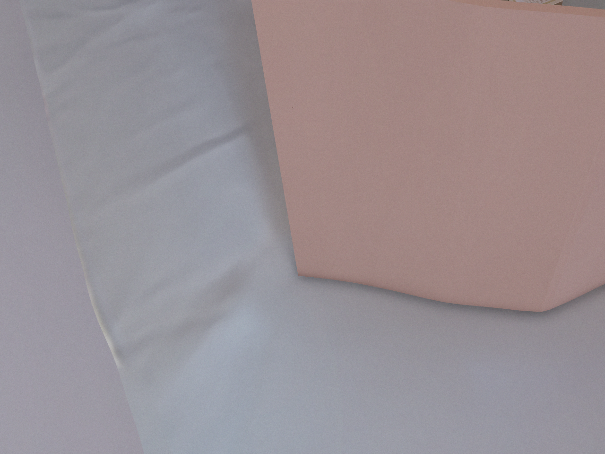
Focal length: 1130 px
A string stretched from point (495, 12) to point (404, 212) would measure 26.1 centimetres.
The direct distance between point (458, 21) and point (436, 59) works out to 4.1 centimetres.
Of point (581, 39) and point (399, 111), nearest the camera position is point (581, 39).
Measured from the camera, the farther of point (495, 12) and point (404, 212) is point (404, 212).
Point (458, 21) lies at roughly 61.3 centimetres from the camera.
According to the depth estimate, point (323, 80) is 70.3 centimetres from the camera.
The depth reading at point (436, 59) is 65.1 centimetres.
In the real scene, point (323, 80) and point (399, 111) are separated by 5.2 centimetres, point to point.
